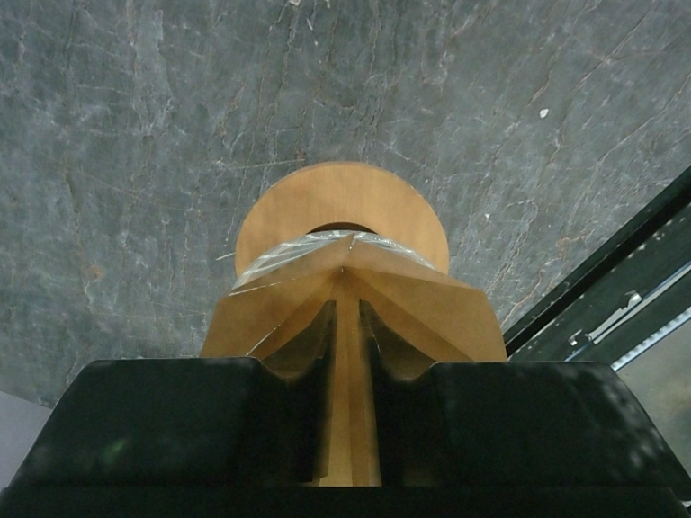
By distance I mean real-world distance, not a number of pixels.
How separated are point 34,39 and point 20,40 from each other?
12mm

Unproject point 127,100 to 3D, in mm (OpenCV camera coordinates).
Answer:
(-188, -137, 266)

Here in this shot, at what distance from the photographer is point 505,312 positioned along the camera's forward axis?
1.192 feet

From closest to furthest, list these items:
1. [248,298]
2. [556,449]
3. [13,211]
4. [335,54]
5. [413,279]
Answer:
[556,449] → [248,298] → [413,279] → [335,54] → [13,211]

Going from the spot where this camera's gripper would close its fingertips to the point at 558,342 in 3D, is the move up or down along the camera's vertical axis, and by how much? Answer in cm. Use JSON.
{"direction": "down", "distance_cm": 8.4}

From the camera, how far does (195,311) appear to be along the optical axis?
1.188ft

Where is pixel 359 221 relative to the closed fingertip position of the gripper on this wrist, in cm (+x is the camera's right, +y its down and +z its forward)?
(0.7, -3.7, 1.9)

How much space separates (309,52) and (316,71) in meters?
0.014

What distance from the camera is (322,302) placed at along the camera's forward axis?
16.9cm

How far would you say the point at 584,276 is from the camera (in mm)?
358

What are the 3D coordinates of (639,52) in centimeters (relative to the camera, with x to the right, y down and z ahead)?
(24.0, -16.8, 25.2)

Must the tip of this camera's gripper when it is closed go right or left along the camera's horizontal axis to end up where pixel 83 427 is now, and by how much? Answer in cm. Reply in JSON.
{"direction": "left", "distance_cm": 2.6}

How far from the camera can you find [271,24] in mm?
244

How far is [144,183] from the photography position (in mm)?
297

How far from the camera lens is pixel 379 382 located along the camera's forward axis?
0.078m

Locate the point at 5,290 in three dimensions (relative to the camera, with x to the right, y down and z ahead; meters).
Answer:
(-0.384, 0.036, 0.349)

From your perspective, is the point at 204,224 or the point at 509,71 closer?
the point at 509,71

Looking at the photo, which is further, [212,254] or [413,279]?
[212,254]

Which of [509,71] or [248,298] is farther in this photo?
[509,71]

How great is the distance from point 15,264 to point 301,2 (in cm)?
39.5

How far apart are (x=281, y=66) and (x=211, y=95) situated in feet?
0.214

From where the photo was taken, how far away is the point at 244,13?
0.788ft

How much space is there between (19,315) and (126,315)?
0.126 m

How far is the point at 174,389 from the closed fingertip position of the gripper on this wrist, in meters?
0.111

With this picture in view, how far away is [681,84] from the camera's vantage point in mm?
262

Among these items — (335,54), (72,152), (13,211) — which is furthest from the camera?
(13,211)

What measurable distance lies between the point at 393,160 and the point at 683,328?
0.406 m
